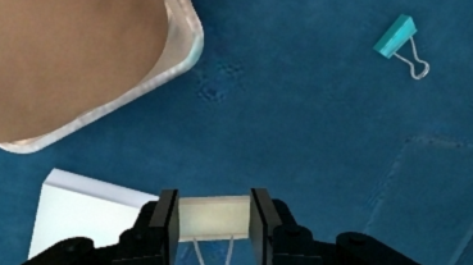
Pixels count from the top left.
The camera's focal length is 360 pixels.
Distance from the fingertips to the teal binder clip near (400, 30): 20.8 cm.
